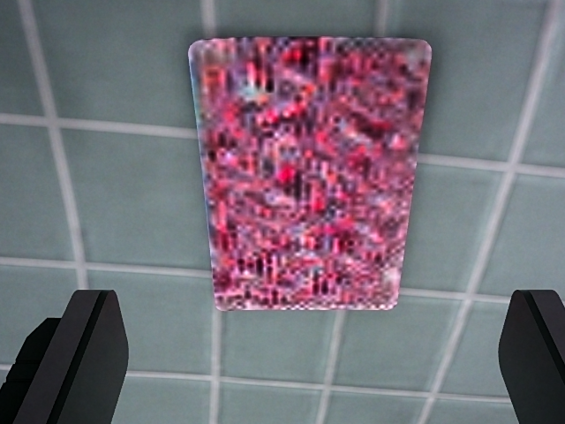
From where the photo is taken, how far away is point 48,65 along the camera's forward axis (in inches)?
5.78

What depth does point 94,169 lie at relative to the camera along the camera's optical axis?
0.163m

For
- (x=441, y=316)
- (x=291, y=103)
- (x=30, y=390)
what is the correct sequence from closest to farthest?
(x=30, y=390)
(x=291, y=103)
(x=441, y=316)

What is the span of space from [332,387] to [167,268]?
0.248 feet

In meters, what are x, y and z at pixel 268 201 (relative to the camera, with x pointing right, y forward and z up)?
(-0.004, 0.165, 0.003)

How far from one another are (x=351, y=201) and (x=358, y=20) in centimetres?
4.9

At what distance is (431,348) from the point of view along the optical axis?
20.1cm

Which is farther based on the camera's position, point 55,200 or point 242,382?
point 242,382

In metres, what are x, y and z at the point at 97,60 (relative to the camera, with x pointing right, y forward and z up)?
(-0.045, 0.146, 0.037)

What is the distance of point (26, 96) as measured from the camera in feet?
0.497

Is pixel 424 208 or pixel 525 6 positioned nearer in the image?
pixel 525 6

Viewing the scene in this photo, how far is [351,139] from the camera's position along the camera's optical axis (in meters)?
0.154

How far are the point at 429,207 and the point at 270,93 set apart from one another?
0.186ft

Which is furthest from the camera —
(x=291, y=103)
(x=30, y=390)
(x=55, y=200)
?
(x=55, y=200)

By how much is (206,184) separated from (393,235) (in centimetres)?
5.5

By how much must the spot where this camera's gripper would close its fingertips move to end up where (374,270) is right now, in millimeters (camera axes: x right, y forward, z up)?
(21, 54, 3)

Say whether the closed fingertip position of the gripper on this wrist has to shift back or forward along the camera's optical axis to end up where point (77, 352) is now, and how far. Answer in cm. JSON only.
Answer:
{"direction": "back", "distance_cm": 2.3}

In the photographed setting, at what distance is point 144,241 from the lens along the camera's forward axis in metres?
0.177

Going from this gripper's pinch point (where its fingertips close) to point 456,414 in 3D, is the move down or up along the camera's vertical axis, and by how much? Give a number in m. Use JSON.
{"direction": "down", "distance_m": 0.055}

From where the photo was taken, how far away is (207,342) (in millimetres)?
201

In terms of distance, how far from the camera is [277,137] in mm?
154

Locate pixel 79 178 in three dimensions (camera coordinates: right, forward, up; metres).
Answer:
(-0.056, 0.165, 0.009)

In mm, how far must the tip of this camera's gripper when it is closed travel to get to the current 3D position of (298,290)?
59

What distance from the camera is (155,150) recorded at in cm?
16.0

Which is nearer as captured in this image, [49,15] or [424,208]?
[49,15]

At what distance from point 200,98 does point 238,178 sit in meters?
0.025
